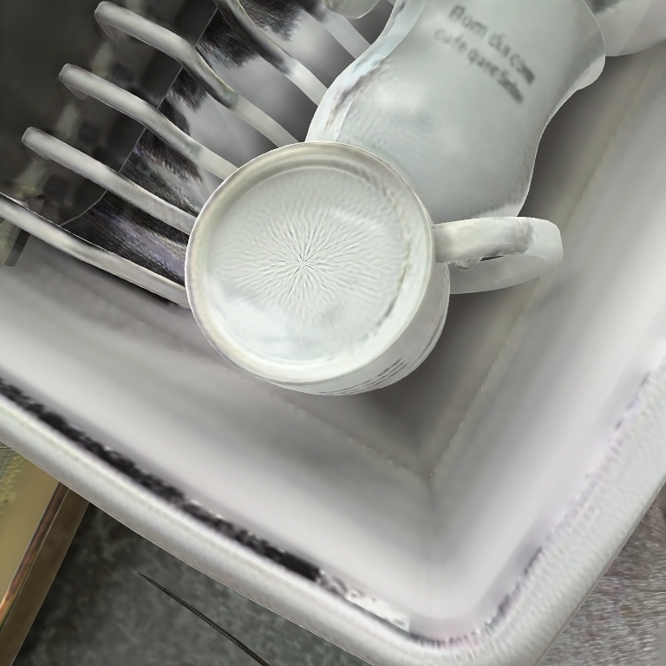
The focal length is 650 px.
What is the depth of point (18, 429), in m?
0.17
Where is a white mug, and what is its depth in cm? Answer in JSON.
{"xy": [313, 238], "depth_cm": 18.7}
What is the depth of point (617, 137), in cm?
26.2
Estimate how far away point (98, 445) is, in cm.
16.9
